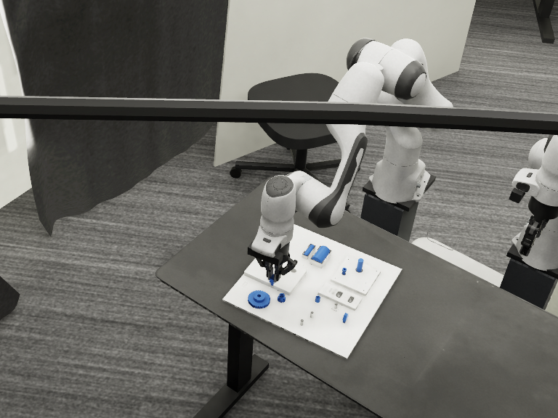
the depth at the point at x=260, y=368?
2.82 metres
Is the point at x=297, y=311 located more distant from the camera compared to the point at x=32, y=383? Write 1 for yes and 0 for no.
0
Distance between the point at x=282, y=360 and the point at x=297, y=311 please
0.85 metres
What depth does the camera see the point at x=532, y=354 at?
2.04 metres
